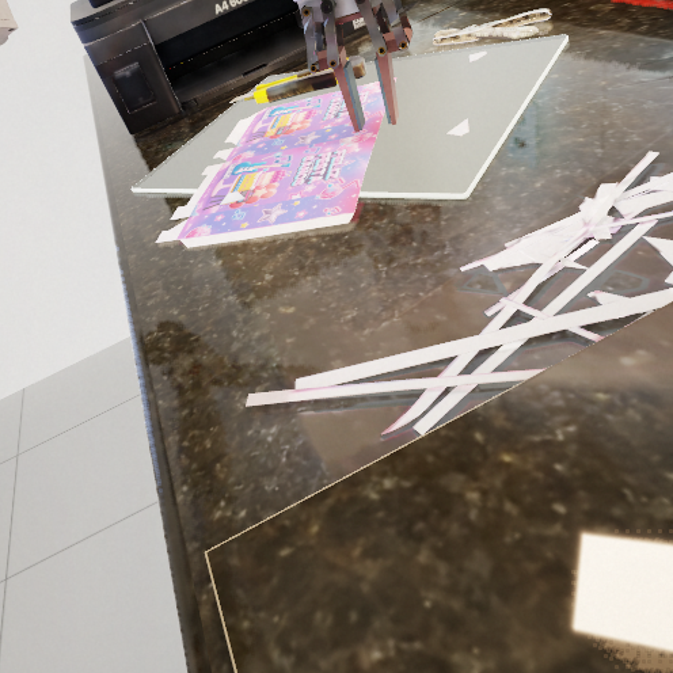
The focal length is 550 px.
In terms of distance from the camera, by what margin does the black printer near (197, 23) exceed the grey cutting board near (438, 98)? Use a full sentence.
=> The depth offset of the black printer near (197, 23) relative to the grey cutting board near (438, 98) is 16.1 cm.
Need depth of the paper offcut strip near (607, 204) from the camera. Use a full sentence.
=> The estimated depth of the paper offcut strip near (607, 204) from the camera is 36.5 cm.
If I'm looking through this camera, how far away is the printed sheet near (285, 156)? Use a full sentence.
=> The estimated depth of the printed sheet near (285, 156) from the camera is 56.5 cm.
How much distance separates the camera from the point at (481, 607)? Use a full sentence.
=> Looking through the camera, the point at (481, 607) is about 18.1 cm away.
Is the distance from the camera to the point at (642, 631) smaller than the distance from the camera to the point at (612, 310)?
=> Yes.
